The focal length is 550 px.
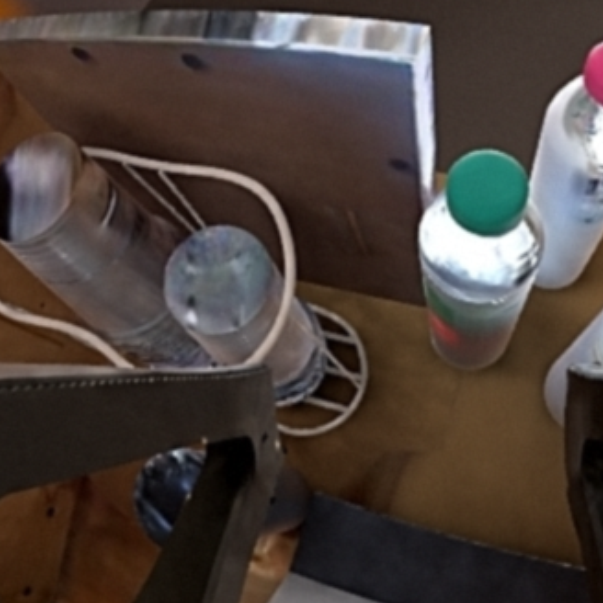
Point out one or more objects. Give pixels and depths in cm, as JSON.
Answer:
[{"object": "large cup", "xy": [118, 298], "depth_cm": 25.3}, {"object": "white wire cup holder", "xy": [260, 188], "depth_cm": 20.9}]

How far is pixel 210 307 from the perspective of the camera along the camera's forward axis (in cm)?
21.5

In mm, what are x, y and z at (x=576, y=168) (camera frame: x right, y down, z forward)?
(112, -55, 202)

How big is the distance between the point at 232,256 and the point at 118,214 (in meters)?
0.057

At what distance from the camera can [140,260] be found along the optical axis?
0.252 meters

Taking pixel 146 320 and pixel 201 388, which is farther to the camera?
pixel 146 320

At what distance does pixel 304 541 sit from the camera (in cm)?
31.5

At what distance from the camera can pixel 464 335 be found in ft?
0.830

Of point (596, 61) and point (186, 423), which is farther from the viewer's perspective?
point (596, 61)

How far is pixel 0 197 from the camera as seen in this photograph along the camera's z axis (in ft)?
0.675

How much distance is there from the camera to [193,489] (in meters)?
0.072

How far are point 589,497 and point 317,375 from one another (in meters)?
0.273

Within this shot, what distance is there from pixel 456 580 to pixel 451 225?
0.713 feet

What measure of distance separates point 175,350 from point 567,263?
0.233m

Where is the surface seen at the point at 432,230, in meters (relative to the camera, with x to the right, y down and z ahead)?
(0.047, -0.025, 0.193)

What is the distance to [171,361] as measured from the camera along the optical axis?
33.3cm

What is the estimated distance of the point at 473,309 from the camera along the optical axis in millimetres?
212
